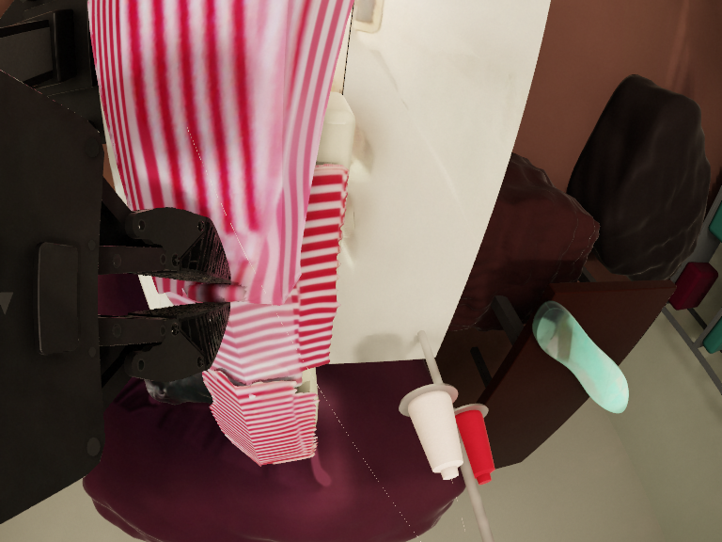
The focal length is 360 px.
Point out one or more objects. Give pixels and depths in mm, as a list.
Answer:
- white thread cone (446, 451): 432 mm

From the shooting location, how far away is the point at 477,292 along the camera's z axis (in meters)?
0.965

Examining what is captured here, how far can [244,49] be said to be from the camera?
13.1 centimetres

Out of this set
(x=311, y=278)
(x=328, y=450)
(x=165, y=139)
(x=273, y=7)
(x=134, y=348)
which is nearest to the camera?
(x=134, y=348)

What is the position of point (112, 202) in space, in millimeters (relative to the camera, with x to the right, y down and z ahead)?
(-76, -21, 91)

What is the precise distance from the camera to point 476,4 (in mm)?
331

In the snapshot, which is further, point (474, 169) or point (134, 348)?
point (474, 169)

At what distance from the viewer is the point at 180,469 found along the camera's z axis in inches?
30.60

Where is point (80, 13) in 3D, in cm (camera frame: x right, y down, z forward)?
(-65.1, -59.6, 50.1)

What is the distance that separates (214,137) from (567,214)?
0.996 m

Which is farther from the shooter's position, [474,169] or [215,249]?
[474,169]

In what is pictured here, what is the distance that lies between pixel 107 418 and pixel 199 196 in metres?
1.096

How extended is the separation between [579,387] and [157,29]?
137.5 centimetres

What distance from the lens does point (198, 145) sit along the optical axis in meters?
0.153

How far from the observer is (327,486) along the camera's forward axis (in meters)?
0.808

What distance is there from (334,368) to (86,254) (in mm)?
1114

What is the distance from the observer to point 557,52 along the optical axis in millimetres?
1015

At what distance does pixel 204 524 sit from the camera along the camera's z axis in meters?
0.721
